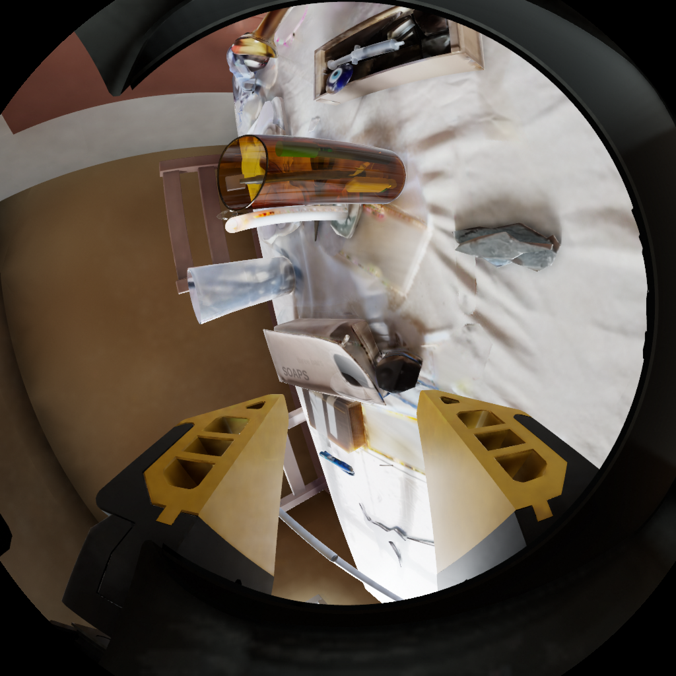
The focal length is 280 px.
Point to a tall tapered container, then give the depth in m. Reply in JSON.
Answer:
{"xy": [244, 286], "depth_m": 0.471}

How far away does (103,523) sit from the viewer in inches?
1.12

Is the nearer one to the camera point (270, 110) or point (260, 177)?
point (260, 177)

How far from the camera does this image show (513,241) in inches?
7.57

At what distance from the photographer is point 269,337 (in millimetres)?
528

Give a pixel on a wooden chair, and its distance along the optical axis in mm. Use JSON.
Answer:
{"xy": [173, 188], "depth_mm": 730}

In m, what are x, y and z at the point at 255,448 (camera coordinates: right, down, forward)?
(-0.022, 0.029, 0.067)

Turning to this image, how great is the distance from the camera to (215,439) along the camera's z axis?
2.51 inches

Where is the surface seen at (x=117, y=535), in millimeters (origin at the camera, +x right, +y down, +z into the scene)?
(-36, 32, 27)

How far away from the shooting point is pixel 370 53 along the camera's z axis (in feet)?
0.616

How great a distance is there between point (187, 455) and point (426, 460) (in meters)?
0.075

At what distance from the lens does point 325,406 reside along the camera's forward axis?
0.544 metres

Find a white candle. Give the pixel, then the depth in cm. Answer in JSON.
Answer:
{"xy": [350, 214], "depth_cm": 35.5}

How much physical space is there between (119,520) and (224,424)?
47mm

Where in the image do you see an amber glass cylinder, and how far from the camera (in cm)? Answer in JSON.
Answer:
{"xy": [286, 185], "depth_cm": 19.9}

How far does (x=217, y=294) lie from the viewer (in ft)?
1.447

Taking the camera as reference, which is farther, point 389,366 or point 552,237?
point 389,366

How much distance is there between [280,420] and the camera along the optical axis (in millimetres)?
91

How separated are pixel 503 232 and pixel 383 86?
0.221m

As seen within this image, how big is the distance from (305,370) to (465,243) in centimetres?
32.2

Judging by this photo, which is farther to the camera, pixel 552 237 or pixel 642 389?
pixel 552 237
